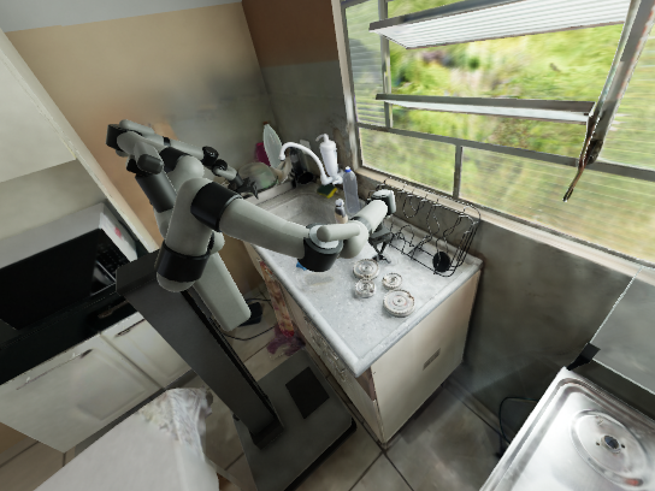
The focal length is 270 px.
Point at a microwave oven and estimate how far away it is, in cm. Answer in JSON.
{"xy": [89, 244], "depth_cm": 112.5}
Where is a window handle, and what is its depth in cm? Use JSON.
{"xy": [584, 155], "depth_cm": 55.0}
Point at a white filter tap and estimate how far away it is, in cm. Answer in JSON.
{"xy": [331, 159], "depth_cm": 122.6}
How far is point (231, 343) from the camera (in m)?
1.879
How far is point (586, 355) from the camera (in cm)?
64.1
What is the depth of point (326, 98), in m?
1.181
